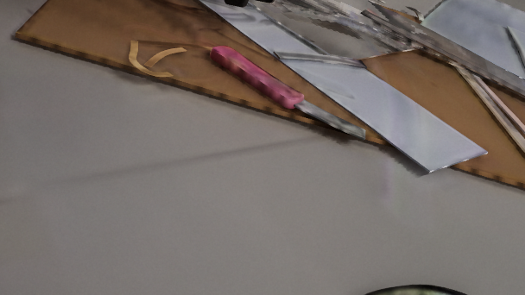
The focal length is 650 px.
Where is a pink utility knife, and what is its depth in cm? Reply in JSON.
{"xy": [223, 59], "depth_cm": 41.3}
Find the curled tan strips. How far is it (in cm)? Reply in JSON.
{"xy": [135, 47], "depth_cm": 40.0}
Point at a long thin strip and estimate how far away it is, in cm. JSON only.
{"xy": [478, 80], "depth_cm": 53.5}
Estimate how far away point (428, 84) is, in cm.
50.0
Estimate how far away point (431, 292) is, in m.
0.27
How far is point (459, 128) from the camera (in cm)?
44.6
